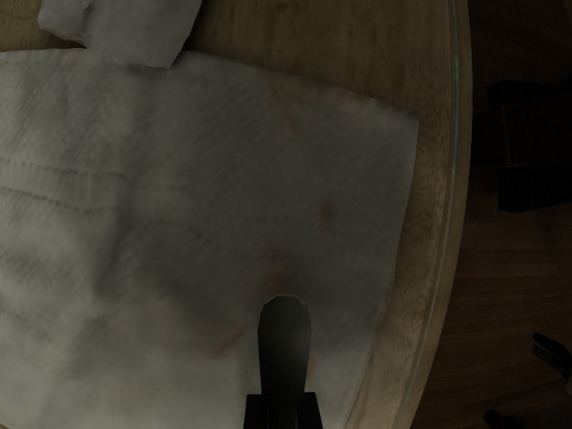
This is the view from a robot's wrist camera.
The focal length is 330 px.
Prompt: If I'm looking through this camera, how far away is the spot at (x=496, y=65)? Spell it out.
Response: One hundred three centimetres.

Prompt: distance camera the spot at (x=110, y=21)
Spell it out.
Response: Twelve centimetres.

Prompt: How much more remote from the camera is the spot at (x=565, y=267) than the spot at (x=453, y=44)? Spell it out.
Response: One hundred two centimetres.

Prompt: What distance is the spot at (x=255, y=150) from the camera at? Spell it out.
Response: Fourteen centimetres.

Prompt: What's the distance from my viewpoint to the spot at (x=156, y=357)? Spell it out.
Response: Fifteen centimetres.

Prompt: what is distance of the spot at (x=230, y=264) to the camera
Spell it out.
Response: Fifteen centimetres.

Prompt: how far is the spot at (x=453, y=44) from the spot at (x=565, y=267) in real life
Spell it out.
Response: One hundred sixty-two centimetres.

